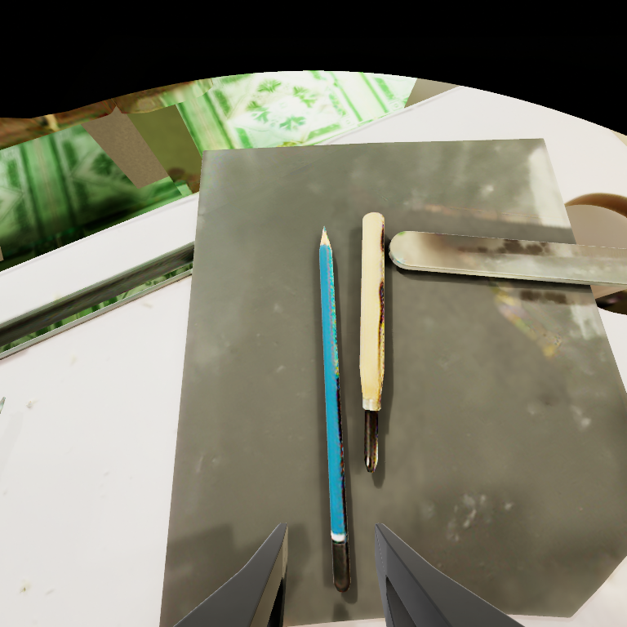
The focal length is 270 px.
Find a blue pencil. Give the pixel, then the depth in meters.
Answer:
(333,421), 0.131 meters

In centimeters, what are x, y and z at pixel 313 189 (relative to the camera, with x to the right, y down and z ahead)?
(0.0, -8.1, 17.6)

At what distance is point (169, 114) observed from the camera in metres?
0.346

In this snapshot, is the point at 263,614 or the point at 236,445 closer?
the point at 263,614

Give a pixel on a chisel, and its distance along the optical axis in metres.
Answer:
[372,300], 0.142 metres

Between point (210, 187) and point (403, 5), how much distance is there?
189mm

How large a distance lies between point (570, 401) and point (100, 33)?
201 millimetres

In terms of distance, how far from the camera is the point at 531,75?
1.3cm

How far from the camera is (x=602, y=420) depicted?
13.7cm

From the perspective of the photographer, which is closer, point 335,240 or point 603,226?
point 335,240

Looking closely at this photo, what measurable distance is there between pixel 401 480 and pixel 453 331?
8.2 centimetres

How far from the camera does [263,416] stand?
0.139 meters

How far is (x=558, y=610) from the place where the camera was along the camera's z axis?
11.7 cm

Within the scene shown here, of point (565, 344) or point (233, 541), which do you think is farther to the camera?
point (565, 344)

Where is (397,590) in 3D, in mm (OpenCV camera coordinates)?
(23, 75, 73)

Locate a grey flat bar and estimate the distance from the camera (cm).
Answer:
[443, 256], 15.8 cm

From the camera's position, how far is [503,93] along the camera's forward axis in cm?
1.2

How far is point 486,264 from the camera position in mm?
156

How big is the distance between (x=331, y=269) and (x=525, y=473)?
141 mm

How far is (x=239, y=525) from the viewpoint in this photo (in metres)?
0.127
